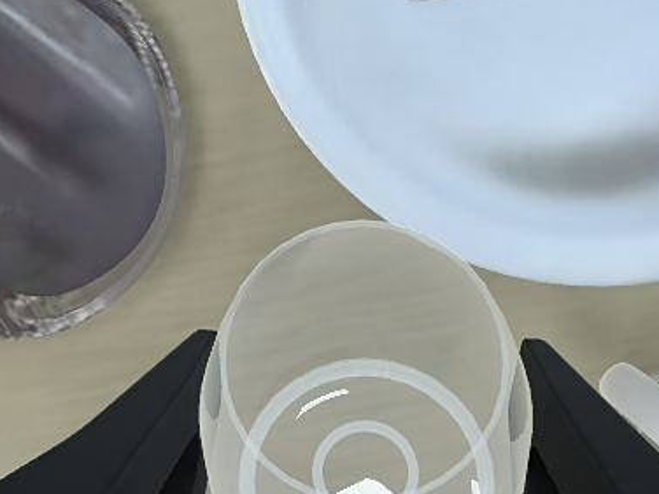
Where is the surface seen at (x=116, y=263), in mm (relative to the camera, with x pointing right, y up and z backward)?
(-76, -6, -273)

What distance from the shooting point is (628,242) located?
21.0 centimetres

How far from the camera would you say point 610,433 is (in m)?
0.081

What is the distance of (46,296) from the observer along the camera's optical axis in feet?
0.902

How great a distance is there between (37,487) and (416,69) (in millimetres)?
210

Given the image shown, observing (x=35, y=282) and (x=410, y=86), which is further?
(x=35, y=282)

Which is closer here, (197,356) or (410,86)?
(197,356)

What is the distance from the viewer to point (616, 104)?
25.5 cm

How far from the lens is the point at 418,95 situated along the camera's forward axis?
25.4cm

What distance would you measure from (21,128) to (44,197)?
2.5 cm

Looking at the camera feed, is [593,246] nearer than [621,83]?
Yes

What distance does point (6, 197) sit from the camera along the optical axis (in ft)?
0.894

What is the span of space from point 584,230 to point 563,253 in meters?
0.010

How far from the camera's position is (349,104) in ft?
0.710

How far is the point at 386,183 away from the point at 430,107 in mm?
55

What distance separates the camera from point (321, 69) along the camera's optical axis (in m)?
0.213

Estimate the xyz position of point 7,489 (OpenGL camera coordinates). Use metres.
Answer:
(-0.029, -0.022, -0.069)

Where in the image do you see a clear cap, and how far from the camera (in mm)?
[377,445], 79 mm
